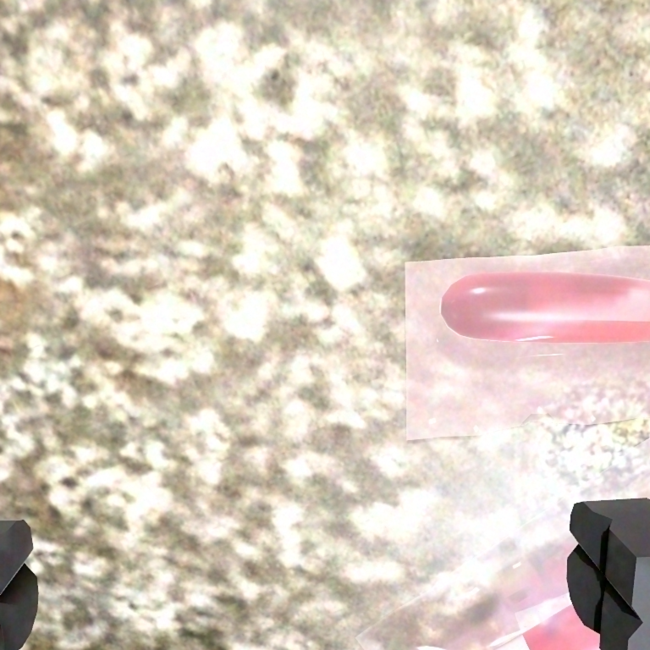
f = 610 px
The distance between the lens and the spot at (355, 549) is 8 inches.
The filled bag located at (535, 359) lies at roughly 6 inches from the camera.
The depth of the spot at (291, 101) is 6 inches.
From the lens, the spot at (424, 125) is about 6 inches away.
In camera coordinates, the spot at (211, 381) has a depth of 7 inches.
